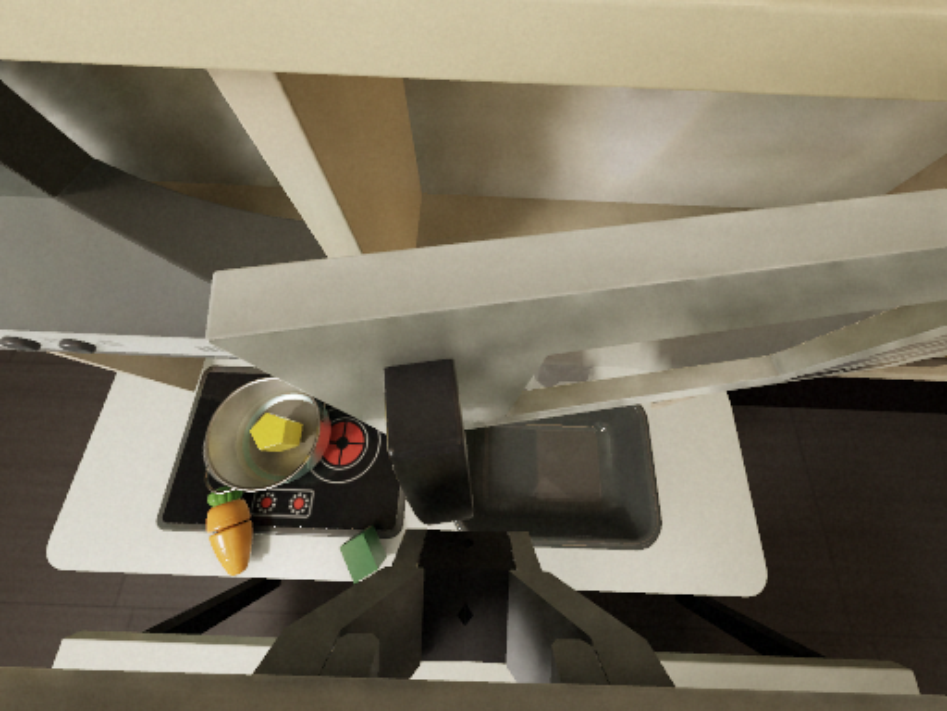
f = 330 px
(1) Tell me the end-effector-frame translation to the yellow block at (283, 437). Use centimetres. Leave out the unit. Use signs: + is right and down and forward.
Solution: (-20.5, 3.8, 28.6)
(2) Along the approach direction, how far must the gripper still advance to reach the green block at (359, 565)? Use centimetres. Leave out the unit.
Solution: 25.2
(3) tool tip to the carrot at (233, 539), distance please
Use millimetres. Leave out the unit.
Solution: 382
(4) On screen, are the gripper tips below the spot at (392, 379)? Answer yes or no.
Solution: yes
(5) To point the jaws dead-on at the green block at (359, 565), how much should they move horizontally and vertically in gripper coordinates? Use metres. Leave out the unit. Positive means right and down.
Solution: (-0.110, 0.157)
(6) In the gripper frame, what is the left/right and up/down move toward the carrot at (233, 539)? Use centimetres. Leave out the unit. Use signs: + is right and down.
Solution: (-24.2, 13.6)
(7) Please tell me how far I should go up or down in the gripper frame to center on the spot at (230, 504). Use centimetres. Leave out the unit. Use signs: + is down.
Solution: 10.5
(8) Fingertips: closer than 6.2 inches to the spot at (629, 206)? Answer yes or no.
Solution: no
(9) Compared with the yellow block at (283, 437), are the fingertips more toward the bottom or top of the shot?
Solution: bottom
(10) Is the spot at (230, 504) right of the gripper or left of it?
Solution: left
